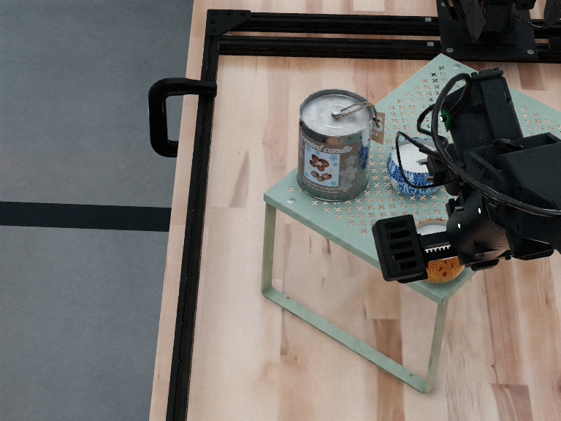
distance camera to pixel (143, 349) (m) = 2.54
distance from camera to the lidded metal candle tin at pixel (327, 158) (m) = 1.38
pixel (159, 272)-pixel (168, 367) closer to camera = pixel (168, 367)
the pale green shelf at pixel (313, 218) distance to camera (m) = 1.40
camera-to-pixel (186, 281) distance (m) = 1.53
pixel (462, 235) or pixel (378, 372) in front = pixel (462, 235)
